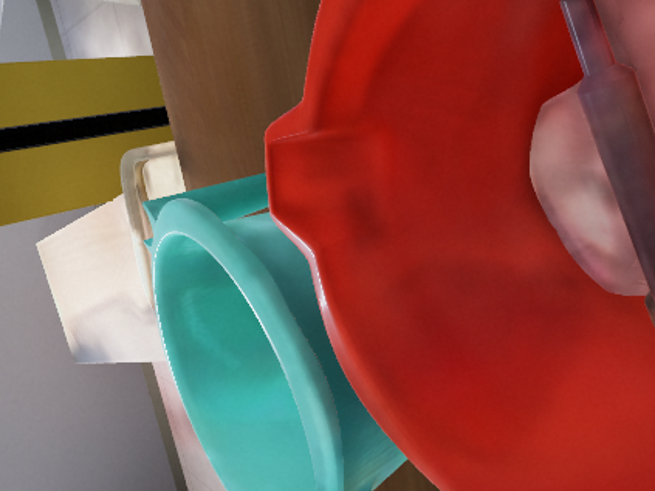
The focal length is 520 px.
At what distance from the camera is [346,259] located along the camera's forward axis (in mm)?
126

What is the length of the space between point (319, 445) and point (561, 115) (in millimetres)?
120

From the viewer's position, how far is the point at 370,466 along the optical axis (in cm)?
15.3

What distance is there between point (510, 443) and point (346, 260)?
0.056 metres

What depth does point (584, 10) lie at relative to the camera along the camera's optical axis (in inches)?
4.20

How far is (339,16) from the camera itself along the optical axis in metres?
0.097

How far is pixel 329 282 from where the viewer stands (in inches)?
4.84

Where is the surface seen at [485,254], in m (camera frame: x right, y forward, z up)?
(0.047, 0.155, -0.003)

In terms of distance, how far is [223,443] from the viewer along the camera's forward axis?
22.4 cm

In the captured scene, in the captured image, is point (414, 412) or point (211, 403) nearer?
point (414, 412)

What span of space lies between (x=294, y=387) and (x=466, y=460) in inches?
1.73

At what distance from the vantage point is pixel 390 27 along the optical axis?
0.104 metres

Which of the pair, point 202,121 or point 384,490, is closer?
point 384,490

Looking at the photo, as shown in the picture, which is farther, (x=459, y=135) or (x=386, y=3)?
(x=459, y=135)

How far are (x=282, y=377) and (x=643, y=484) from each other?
0.550 feet

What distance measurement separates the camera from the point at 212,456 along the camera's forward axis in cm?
22.0

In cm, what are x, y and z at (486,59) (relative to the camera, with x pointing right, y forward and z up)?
(4.1, 13.3, 4.8)
